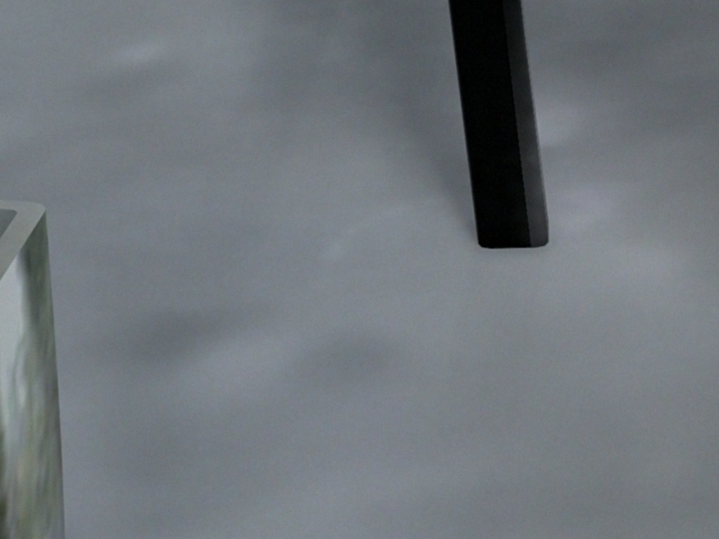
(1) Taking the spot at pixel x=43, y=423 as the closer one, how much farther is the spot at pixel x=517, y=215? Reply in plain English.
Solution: Measured from the camera, the spot at pixel x=517, y=215 sits behind the spot at pixel x=43, y=423 by 23.2 cm.
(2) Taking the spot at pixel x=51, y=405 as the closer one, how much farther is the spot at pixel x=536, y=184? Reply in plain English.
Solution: Measured from the camera, the spot at pixel x=536, y=184 sits behind the spot at pixel x=51, y=405 by 22.2 cm.
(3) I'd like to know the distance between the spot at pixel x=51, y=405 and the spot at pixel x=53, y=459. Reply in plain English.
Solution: The distance of the spot at pixel x=51, y=405 from the spot at pixel x=53, y=459 is about 1.5 cm.
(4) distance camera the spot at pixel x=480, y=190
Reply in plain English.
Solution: The spot at pixel x=480, y=190 appears at a camera distance of 100.0 cm.
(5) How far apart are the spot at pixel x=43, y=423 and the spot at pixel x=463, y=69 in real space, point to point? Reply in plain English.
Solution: Measured point to point, the spot at pixel x=43, y=423 and the spot at pixel x=463, y=69 are 25.9 cm apart.
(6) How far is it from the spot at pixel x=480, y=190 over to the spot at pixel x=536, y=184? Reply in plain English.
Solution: Measured in 3D, the distance from the spot at pixel x=480, y=190 to the spot at pixel x=536, y=184 is 1.7 cm.
